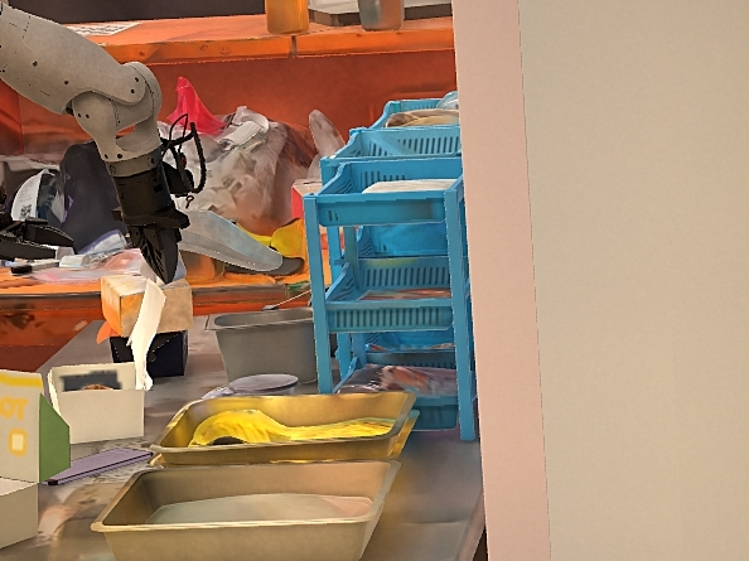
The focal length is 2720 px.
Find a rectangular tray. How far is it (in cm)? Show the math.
Location: (399, 401)
Opposite edges: (161, 433), (403, 423)
Apparent size = sqrt((403 - 161)**2 + (433 - 423)**2) = 242 px
Physical size ~ 30.7 cm
Depth = focal length * physical size / apparent size = 2720 * 30.7 / 242 = 345.1 cm
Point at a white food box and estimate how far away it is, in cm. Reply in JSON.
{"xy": [81, 416], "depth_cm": 363.1}
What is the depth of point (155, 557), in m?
3.010
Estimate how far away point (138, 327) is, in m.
3.785
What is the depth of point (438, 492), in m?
3.281
